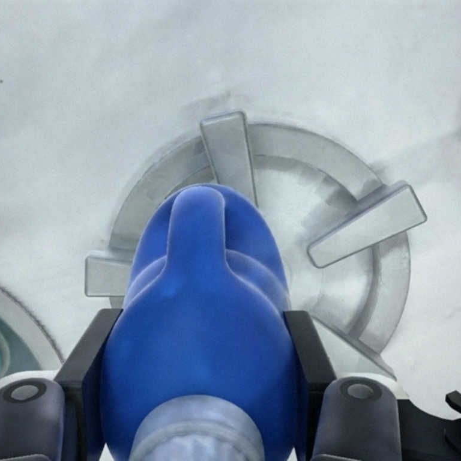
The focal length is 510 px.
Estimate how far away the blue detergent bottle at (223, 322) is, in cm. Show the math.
Physical size ≈ 3.5 cm
Endpoints: (116, 322), (284, 322)
Size in pixels = 284 - 116 = 168 px
Distance = focal length * physical size / size in pixels = 510 * 3.5 / 168 = 10.6 cm
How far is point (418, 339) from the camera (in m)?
0.24
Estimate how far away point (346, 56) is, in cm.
20.7
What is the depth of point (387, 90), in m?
0.21
